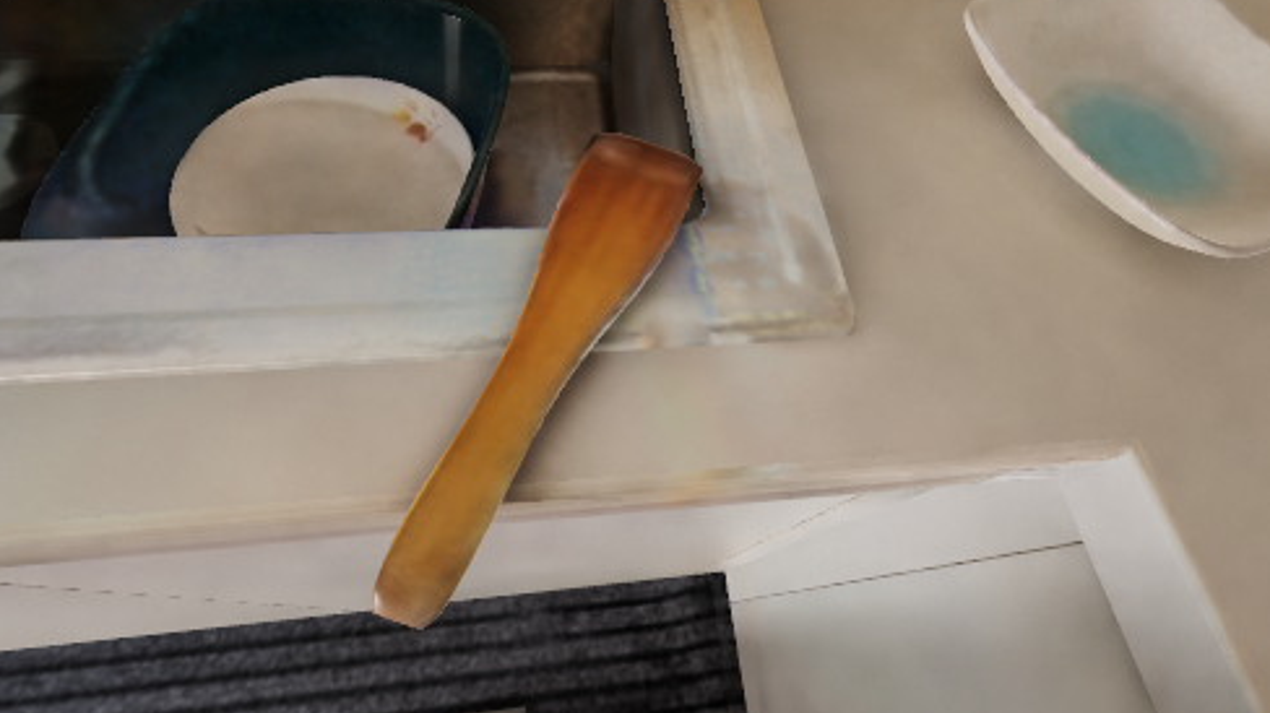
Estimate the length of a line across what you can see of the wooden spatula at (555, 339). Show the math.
Actual size ≈ 19.3 cm
Endpoints: (412, 626), (654, 143)
Apparent size = sqrt((654 - 412)^2 + (626 - 143)^2) = 540 px
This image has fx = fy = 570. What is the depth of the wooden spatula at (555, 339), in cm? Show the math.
Distance = focal length * actual size / apparent size = 570 * 19.3 / 540 = 20.4 cm
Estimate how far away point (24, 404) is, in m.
0.180
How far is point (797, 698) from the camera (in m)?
0.587
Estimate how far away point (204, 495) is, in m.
0.173
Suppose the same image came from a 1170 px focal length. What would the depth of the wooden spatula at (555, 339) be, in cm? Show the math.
Distance = focal length * actual size / apparent size = 1170 * 19.3 / 540 = 41.8 cm
